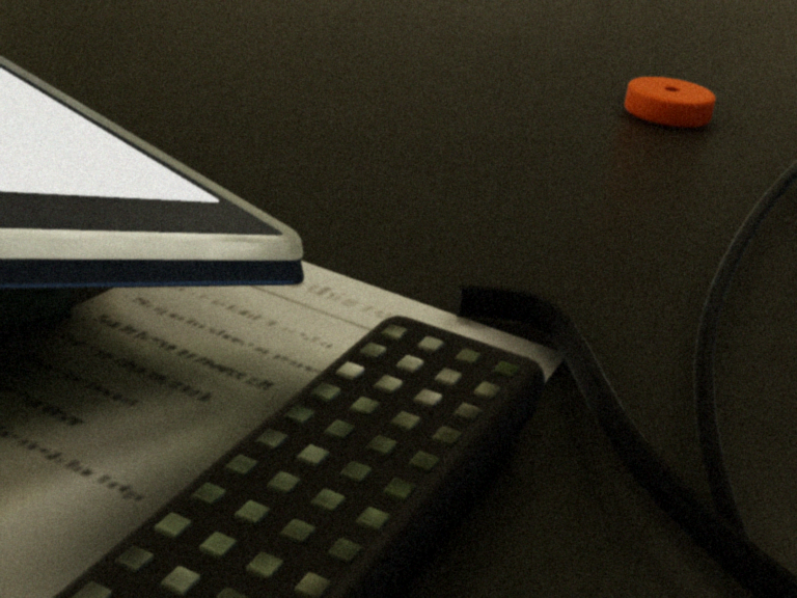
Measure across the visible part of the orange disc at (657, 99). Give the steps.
True span ≈ 3.6 cm
Edges: (626, 93), (712, 110)
Apparent span = √((712 - 626)² + (110 - 93)²) = 88 px
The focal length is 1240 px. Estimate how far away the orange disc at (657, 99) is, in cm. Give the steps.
Distance = focal length × true span / apparent span = 1240 × 3.6 / 88 = 50.7 cm
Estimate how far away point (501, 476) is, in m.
0.27
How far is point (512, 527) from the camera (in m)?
0.25
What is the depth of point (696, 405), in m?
0.29
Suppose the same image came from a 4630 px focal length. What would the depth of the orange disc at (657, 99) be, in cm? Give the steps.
Distance = focal length × true span / apparent span = 4630 × 3.6 / 88 = 189.4 cm
